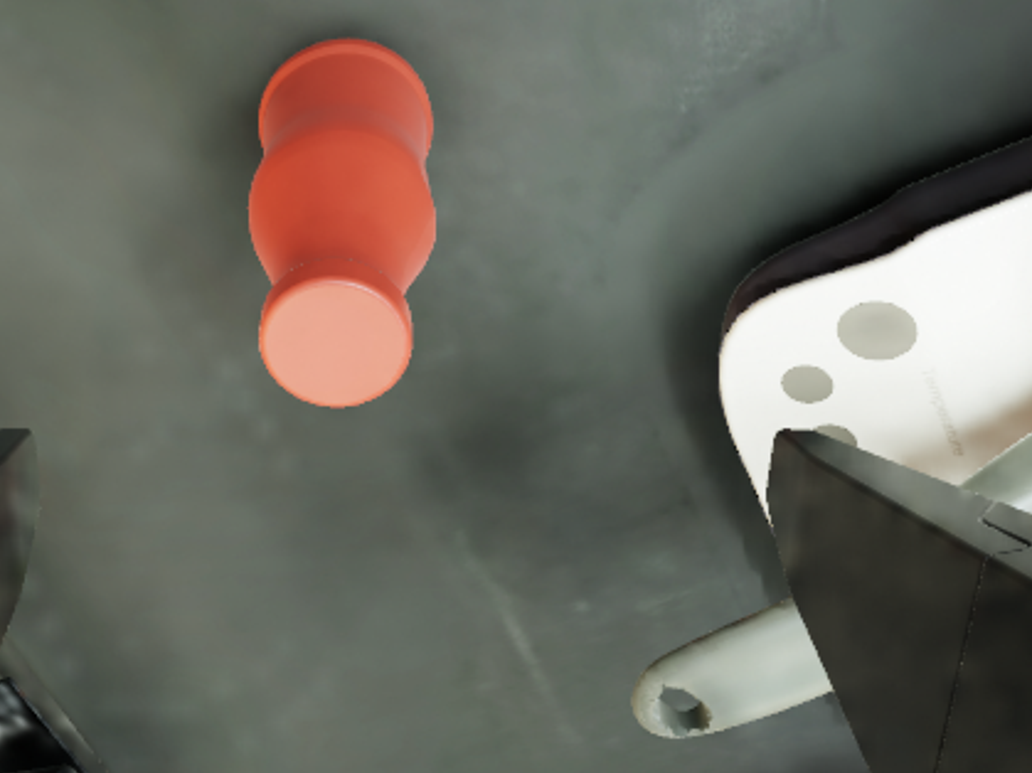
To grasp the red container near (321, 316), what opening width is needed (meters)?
About 0.028 m.
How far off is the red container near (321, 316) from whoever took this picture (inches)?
About 8.8 in.
